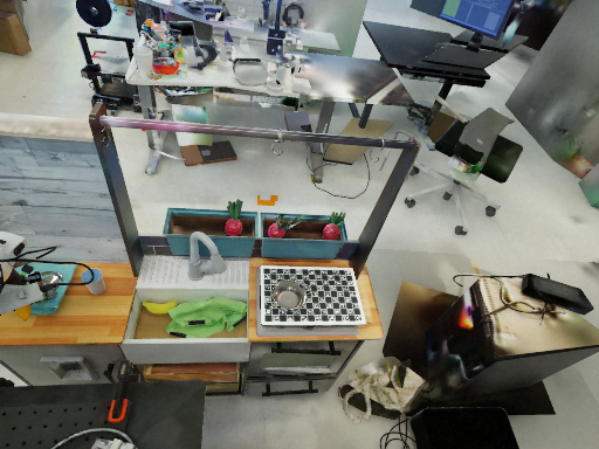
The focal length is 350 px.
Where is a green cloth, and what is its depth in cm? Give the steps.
Position in the image: (206, 313)
Edge pixels: (165, 327), (246, 307)
Size in pixels = √((246 − 165)² + (327 − 307)²) = 83 px
Physical size ≈ 24.3 cm
Depth = focal length × physical size / size in pixels = 350 × 24.3 / 83 = 102.5 cm
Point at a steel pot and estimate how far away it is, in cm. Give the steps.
Position in the image: (289, 296)
Edge pixels: (271, 291), (305, 300)
Size in pixels = √((305 − 271)² + (300 − 291)²) = 35 px
Physical size ≈ 10.0 cm
Depth = focal length × physical size / size in pixels = 350 × 10.0 / 35 = 100.0 cm
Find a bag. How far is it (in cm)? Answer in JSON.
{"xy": [397, 379], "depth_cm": 148.7}
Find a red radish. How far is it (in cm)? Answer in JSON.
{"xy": [236, 229], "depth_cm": 100.8}
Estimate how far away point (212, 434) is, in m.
1.284
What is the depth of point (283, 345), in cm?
106.6
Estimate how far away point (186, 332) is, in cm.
102.2
